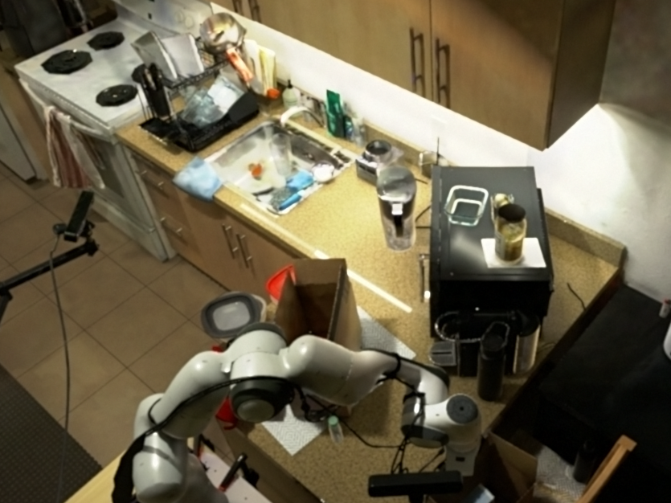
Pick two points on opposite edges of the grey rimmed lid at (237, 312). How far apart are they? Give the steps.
Real size ~ 18.2 cm
Endpoints: (201, 325), (259, 306)
Size in the image = sqrt((259 - 201)**2 + (325 - 306)**2) = 61 px
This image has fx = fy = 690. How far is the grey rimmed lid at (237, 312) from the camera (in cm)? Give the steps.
Distance = focal length * real size / size in the image = 690 * 18.2 / 61 = 205.9 cm
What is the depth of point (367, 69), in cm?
217.6
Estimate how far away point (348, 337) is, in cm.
197.2
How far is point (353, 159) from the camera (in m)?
2.83
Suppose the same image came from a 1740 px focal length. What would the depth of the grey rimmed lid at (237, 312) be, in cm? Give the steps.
Distance = focal length * real size / size in the image = 1740 * 18.2 / 61 = 519.1 cm
